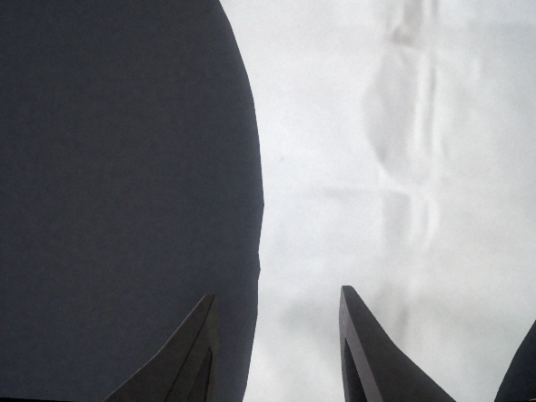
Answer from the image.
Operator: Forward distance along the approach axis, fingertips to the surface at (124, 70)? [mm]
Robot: That'd be 48 mm.
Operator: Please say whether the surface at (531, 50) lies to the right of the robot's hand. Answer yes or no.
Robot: Yes
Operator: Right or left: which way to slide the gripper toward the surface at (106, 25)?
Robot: left
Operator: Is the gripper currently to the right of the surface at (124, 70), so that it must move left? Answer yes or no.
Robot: Yes
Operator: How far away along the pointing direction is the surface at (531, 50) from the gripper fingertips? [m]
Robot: Still 0.049 m.
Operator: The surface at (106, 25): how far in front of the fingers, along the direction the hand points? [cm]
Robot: Close to 5.4 cm.
